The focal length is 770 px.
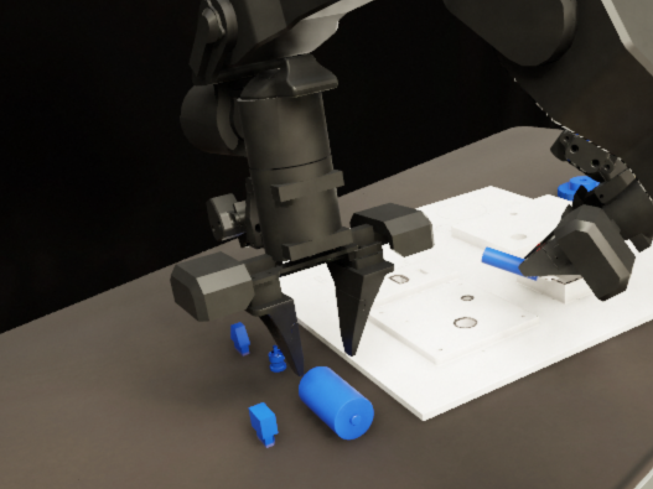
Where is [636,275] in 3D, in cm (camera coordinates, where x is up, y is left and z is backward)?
(-3.0, -30.0, -74.2)

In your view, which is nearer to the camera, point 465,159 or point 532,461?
point 532,461

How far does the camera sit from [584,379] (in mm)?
597

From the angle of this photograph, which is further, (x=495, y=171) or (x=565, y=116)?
(x=495, y=171)

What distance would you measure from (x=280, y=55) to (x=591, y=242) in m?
0.244

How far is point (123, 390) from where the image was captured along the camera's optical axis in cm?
66.5

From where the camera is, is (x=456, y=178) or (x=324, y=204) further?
(x=456, y=178)

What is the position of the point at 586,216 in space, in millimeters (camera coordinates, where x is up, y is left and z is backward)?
(20, -182, -537)

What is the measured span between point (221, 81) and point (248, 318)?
0.306 m

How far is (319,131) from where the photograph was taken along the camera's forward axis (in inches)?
20.19

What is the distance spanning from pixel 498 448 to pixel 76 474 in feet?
0.993

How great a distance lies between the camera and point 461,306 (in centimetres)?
70.6

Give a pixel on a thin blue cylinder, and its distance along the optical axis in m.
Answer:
[487,258], 0.661 m

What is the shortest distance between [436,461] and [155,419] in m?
0.231

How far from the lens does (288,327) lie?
532 mm

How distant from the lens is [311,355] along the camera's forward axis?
68.3 cm

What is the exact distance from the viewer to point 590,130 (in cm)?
29.6

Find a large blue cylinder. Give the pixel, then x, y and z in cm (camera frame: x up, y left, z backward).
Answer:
[324, 391], at (-10.9, 0.2, -56.8)

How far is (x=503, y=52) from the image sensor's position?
302mm
